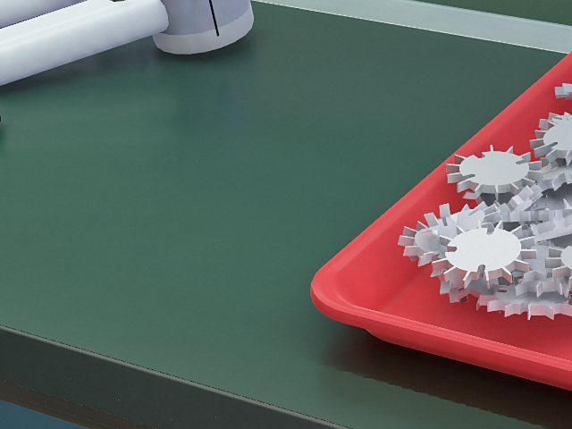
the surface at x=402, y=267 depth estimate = 876 mm
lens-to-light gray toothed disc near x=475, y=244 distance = 828 mm
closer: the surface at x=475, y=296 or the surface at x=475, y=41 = the surface at x=475, y=296
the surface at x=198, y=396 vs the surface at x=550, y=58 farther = the surface at x=550, y=58
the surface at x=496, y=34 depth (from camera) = 1141 mm
